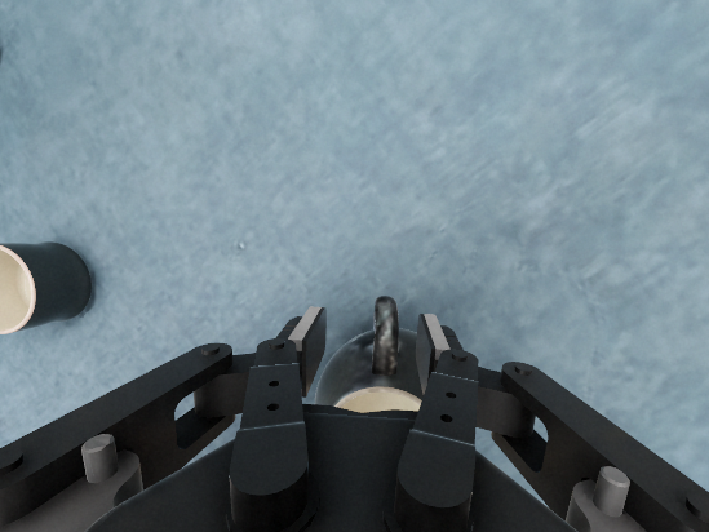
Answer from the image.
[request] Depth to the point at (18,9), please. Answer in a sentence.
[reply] The point at (18,9) has a depth from the camera of 25.7 centimeters.
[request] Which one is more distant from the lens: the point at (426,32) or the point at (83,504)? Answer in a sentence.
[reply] Of the two, the point at (426,32) and the point at (83,504), the farther is the point at (426,32).
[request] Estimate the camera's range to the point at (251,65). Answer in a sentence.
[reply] The estimated depth of the point at (251,65) from the camera is 23.0 centimeters.
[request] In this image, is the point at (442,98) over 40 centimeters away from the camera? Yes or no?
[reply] No
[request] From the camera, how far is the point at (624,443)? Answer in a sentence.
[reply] From the lens, the point at (624,443) is about 7.0 centimeters away.
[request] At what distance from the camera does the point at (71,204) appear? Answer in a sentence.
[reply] The point at (71,204) has a depth from the camera of 26.3 centimeters.
